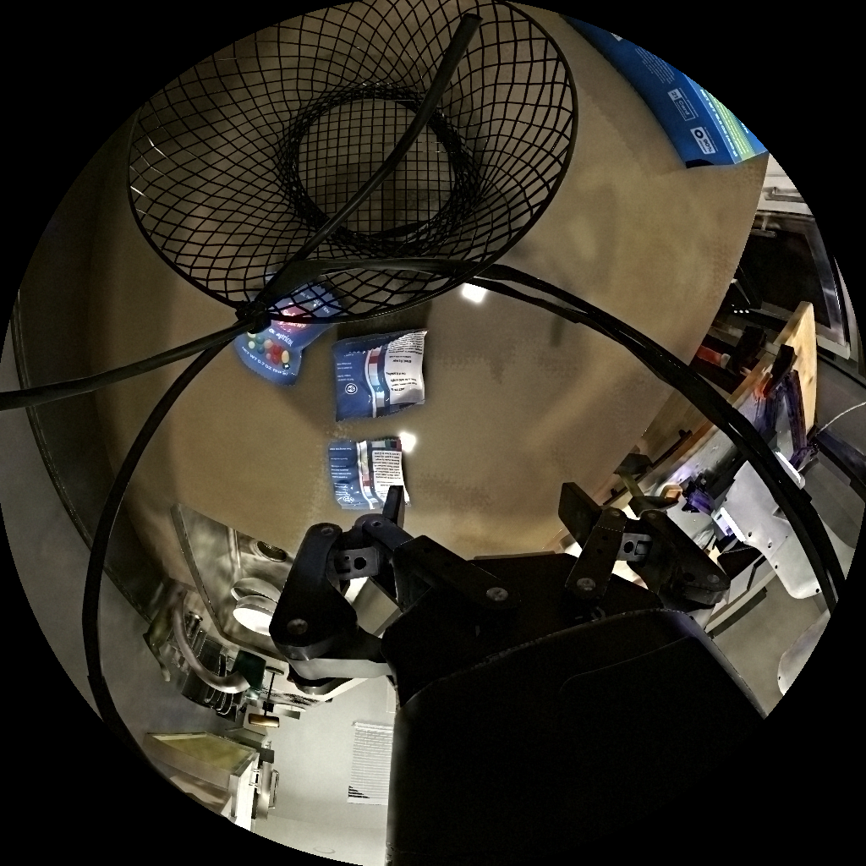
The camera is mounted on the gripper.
Prompt: In the approach direction, what's the distance between the fingertips and the blue snack packet at (x=366, y=464)? [inches] Round it. Format: JSON
Response: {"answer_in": 3}

Prompt: In the approach direction, what's the distance between the fingertips and the spot at (x=515, y=528)? [inches] Round it. Format: JSON
Response: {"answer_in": 5}

Prompt: In the approach direction, what's the distance between the fingertips and the spot at (x=534, y=337)? [inches] Round it. Format: JSON
Response: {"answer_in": 2}

Prompt: I'd like the distance from the camera to the spot at (x=618, y=368). [inches] Round it. Format: JSON
Response: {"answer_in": 8}

Prompt: Which direction and how far sideways to align the fingertips with the blue snack packet at (x=366, y=464)? [inches] Round it. Format: JSON Use signs: + is right.
Response: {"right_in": -3}

Prompt: In the left-right direction, how far is the spot at (x=534, y=337) from the fingers? [inches] Round it. Format: JSON Count right as positive.
Response: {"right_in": 2}

